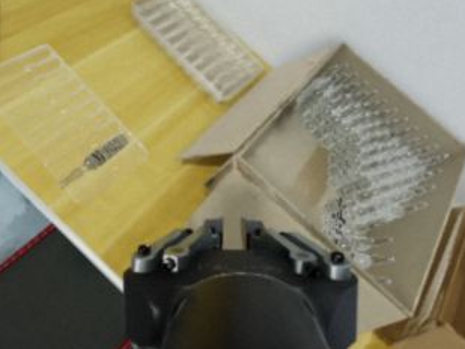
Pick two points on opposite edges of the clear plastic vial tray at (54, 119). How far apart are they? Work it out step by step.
Physical size ≈ 10.4 cm
Opposite edges: (27, 146), (90, 90)
Size in the image = sqrt((90 - 27)^2 + (146 - 90)^2) = 84 px
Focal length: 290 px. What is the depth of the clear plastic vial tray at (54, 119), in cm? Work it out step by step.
Distance = focal length * physical size / size in the image = 290 * 10.4 / 84 = 35.9 cm
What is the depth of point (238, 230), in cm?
30.1
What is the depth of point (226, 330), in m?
0.063
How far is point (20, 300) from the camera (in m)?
0.683
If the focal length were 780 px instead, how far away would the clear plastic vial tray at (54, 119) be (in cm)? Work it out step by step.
Distance = focal length * physical size / size in the image = 780 * 10.4 / 84 = 96.6 cm
